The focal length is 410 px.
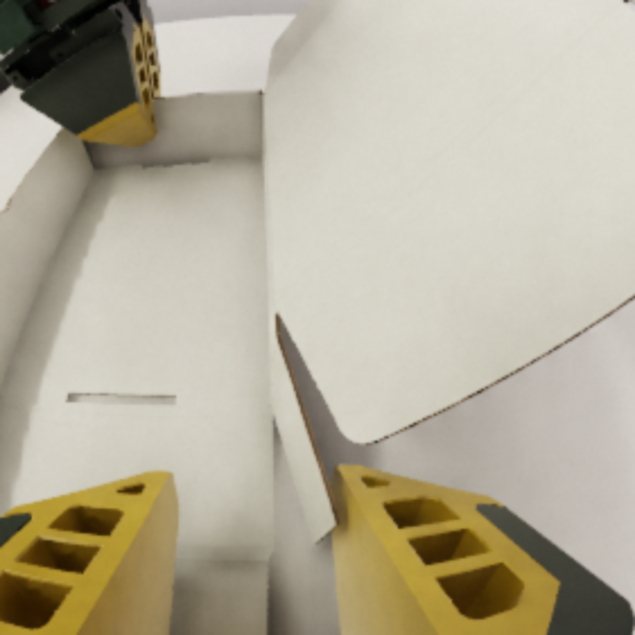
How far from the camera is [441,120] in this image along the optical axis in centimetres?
7.1

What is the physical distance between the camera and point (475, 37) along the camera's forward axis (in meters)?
0.069

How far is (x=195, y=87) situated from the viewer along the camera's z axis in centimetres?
28.8

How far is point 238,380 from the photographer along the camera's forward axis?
127 millimetres

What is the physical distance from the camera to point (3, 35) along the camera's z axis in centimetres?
9.4

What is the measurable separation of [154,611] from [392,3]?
6.72 inches

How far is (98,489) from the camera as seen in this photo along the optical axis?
6.6 cm

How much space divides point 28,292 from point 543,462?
0.665 ft

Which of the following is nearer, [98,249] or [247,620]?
[247,620]

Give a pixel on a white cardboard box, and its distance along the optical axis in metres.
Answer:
[416,168], 0.073 metres

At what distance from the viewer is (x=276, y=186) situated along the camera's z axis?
0.123m

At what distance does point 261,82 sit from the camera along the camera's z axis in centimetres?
29.7

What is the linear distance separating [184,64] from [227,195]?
0.249 m

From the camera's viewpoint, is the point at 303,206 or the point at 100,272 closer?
the point at 303,206

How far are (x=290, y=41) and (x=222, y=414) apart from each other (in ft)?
0.578

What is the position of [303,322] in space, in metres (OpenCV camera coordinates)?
(-0.003, 0.001, 0.085)

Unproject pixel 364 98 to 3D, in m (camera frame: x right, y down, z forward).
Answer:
(0.014, -0.057, 0.098)
